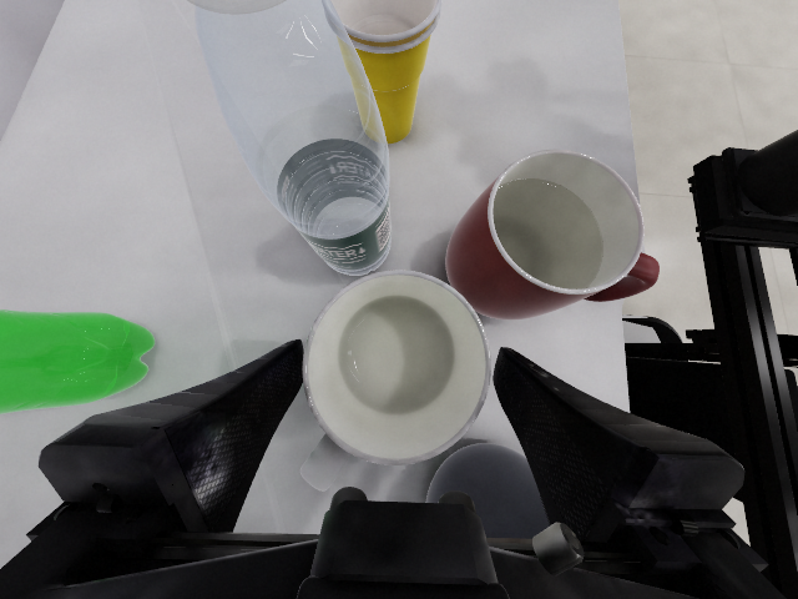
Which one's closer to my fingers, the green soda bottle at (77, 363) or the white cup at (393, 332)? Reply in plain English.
Closest is the white cup.
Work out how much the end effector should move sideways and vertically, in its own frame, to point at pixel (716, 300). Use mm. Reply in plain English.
Move the gripper 394 mm right and 31 mm down.
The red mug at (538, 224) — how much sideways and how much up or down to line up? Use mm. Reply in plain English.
85 mm right and 65 mm up, roughly.
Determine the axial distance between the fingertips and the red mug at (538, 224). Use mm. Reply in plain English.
49 mm along the approach axis.
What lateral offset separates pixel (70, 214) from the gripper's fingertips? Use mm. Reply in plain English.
Maybe 293 mm left.
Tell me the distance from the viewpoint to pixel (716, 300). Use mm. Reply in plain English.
Approximately 290 mm.
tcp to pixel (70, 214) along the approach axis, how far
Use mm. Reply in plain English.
112 mm in the pointing direction.
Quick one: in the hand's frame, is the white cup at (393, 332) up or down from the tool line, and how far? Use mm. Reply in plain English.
It's 19 mm down in the gripper's frame.
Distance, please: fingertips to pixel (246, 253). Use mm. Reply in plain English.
That's about 171 mm.
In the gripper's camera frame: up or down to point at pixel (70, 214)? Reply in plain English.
Up, as the camera sees it.
